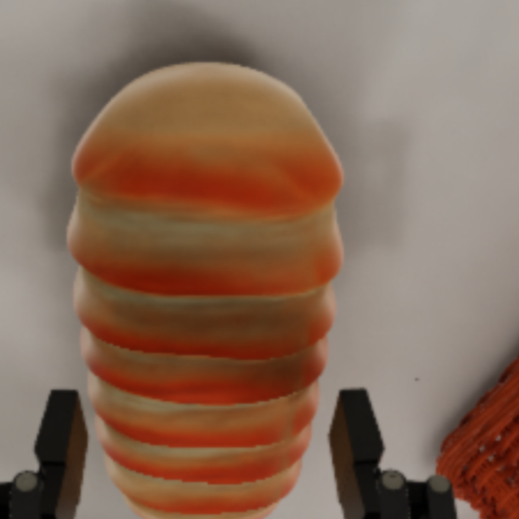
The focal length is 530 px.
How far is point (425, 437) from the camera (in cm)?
20.0
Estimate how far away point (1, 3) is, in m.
0.109
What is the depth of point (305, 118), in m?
0.098
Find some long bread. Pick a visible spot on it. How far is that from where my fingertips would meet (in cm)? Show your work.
Where the fingertips would meet: at (208, 425), depth ≈ 12.1 cm
Long bread: at (206, 245), depth ≈ 9.9 cm
Forward = object depth − fingertip depth = 9.9 − 12.1 = -2.2 cm
Right of the fingertips ≈ -0.1 cm
Down from the fingertips ≈ -4.0 cm
Total distance = √(forward² + right² + down²) = √((-2.2)² + (-0.1)² + (-4.0)²) = 4.6 cm
